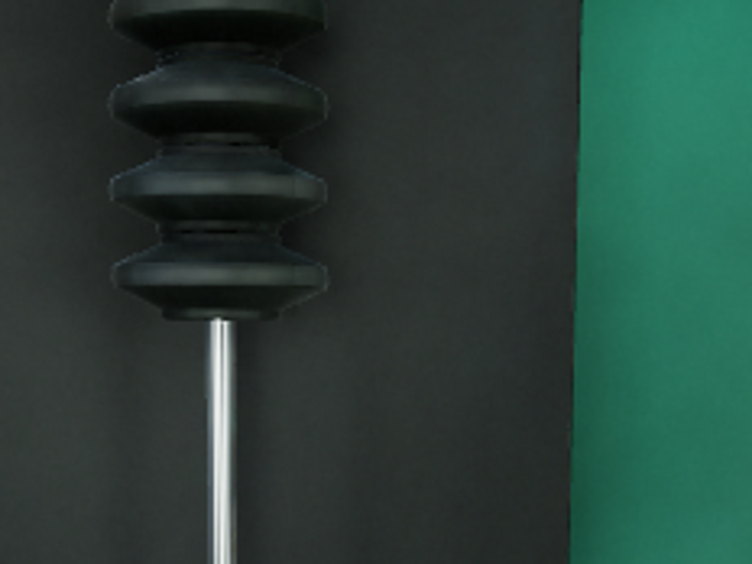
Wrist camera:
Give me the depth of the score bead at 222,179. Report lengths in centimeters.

17.8 cm.

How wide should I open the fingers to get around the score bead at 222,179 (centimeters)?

1.2 cm.

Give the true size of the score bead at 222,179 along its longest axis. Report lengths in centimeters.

3.0 cm.

